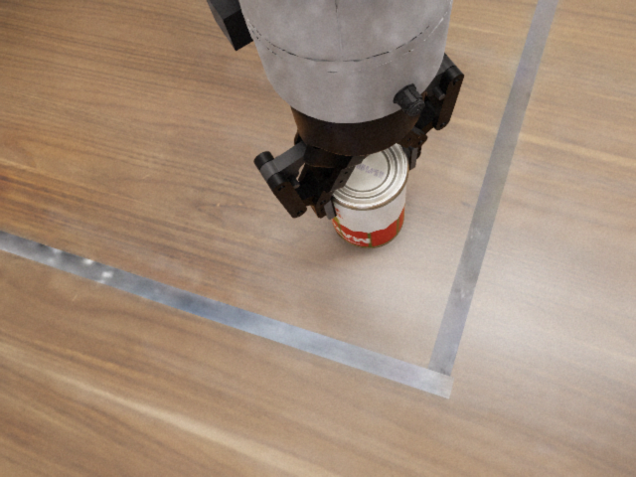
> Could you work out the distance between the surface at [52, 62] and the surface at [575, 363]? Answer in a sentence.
It comes to 607mm.
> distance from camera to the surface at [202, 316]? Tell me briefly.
470mm from the camera.
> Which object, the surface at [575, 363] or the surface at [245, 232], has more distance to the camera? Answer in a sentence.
The surface at [245, 232] is the more distant one.
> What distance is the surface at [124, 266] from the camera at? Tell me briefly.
Depth: 493mm.
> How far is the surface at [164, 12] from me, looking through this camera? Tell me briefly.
588mm or so.
